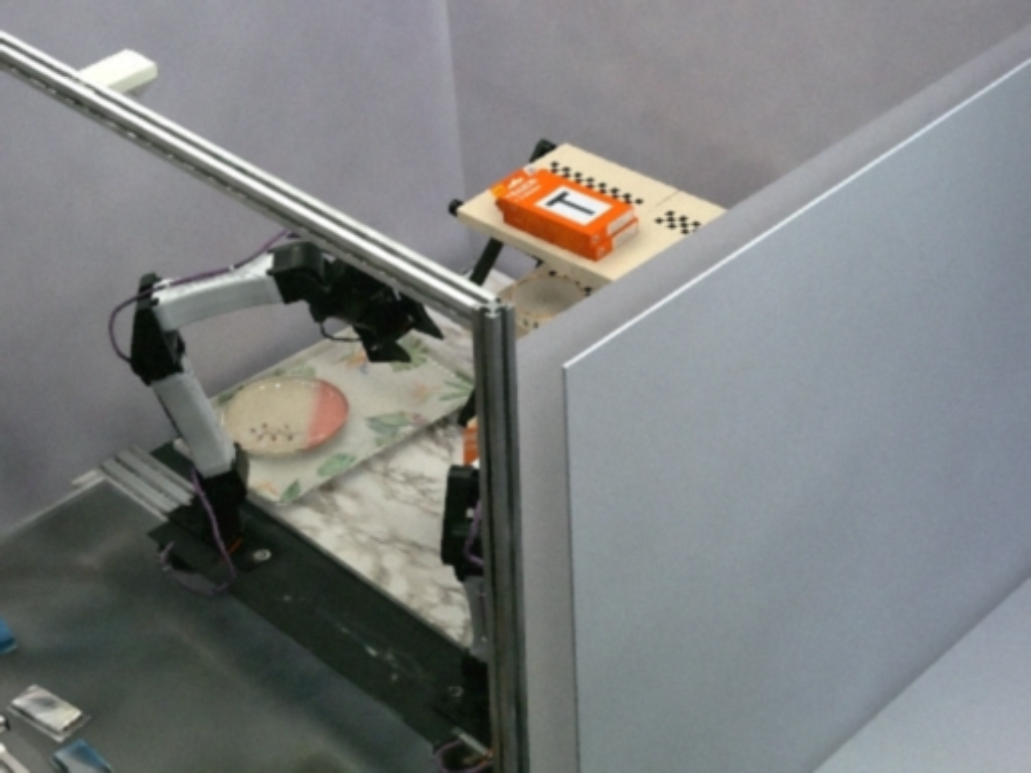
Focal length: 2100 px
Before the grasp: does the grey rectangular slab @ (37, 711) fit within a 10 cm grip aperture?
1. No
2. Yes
2
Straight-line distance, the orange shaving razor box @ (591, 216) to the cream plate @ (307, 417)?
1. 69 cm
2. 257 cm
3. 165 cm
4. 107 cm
1
